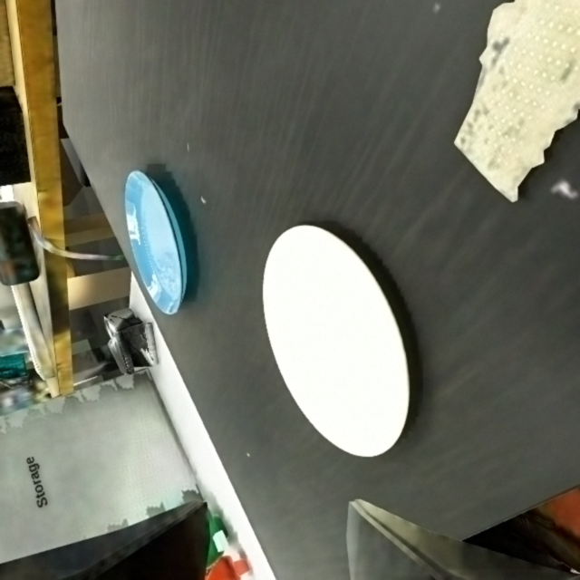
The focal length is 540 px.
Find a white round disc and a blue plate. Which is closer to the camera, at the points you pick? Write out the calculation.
White round disc: pixel (353, 323), depth ≈ 20.7 cm
Blue plate: pixel (156, 210), depth ≈ 36.4 cm
Compare the depths: 20.7 < 36.4
Answer: white round disc
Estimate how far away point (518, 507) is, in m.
0.16
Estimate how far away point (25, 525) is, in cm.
77.6
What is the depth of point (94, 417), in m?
0.89
